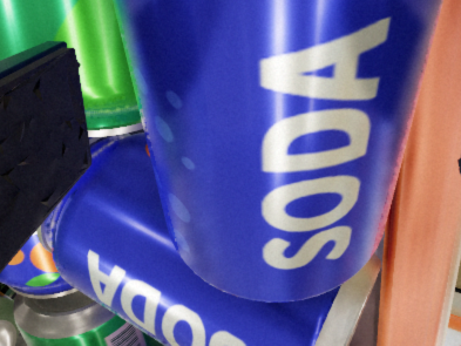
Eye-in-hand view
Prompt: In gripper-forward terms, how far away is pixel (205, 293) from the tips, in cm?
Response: 1.9 cm

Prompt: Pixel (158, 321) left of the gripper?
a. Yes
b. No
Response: a

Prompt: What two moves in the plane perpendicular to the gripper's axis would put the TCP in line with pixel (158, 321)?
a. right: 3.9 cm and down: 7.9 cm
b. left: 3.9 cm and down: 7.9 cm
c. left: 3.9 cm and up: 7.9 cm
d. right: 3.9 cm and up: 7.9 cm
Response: b

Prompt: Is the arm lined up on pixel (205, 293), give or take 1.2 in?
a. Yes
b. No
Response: b

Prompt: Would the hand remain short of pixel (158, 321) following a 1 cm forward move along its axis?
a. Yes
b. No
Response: a

